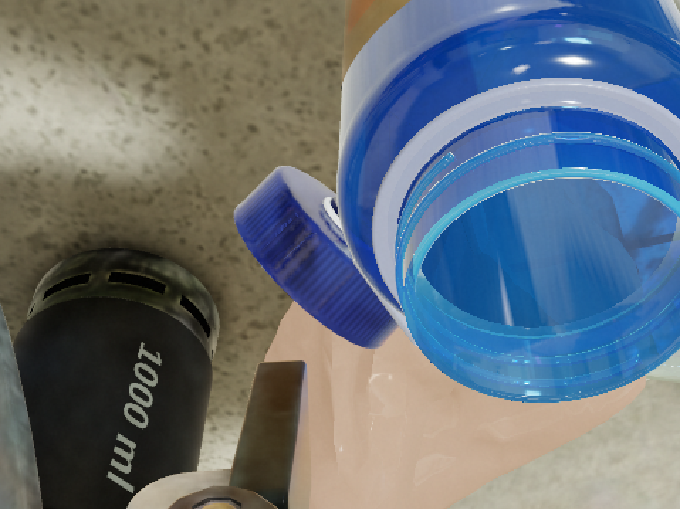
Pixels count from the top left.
The blue water bottle located at x=535, y=177 or the spot at x=161, y=458, farther from camera?
Answer: The spot at x=161, y=458
I'd like the distance from the camera to the spot at x=135, y=421.
Answer: Approx. 481 mm
depth from camera for the spot at x=24, y=50
Answer: Approx. 497 mm
please estimate depth for the spot at x=213, y=274
Answer: Approx. 579 mm
Estimate depth: the spot at x=181, y=145.
Answer: Approx. 527 mm
